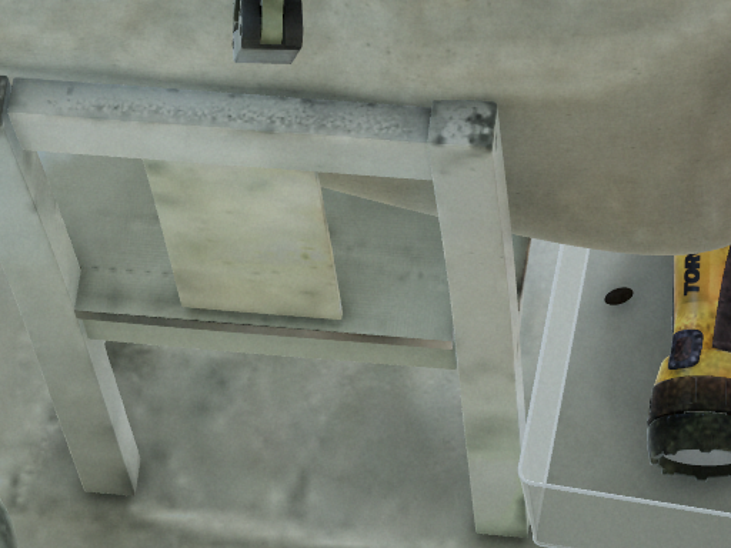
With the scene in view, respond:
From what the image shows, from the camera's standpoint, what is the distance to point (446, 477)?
2.43 m

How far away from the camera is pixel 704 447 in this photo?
231.8cm

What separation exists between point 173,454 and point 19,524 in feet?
0.33

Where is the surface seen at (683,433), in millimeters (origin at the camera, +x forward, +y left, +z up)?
(2325, -180, -90)

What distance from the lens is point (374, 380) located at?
2.46 metres

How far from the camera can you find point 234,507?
2.43m

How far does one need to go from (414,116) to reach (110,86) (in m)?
0.15

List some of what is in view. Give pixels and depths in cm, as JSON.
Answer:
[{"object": "white small chair", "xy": [154, 246], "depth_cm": 218.7}]

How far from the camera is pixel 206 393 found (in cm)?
246.2

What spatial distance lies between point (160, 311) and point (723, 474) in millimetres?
383

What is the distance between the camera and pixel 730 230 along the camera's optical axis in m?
2.11

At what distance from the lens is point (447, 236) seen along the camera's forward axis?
2.03m

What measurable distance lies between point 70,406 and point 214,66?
419 millimetres

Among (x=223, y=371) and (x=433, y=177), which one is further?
(x=223, y=371)

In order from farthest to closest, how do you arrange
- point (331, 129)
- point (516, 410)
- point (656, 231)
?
1. point (516, 410)
2. point (656, 231)
3. point (331, 129)

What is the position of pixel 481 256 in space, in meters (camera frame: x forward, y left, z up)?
(2.047, -0.058, 0.009)

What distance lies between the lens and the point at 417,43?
6.254 feet

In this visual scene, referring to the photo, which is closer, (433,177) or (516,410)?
(433,177)
